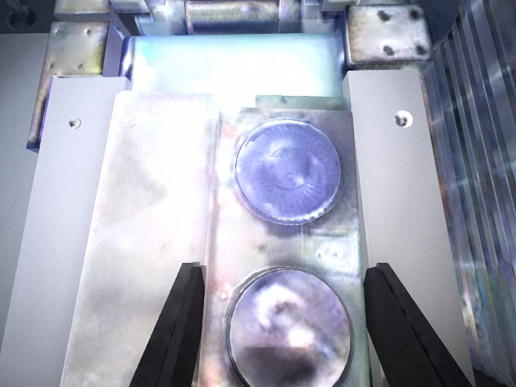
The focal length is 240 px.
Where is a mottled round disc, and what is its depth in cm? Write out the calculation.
Position in the image: (292, 328)
Edge pixels: (230, 328), (349, 328)
Size in the image = 349 - 230 = 119 px
Real size ≈ 4.4 cm
Distance from the camera = focal length · real size / size in the image = 240 · 4.4 / 119 = 8.9 cm
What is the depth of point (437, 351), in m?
0.06
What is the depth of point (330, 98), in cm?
12.3
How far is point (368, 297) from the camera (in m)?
0.09
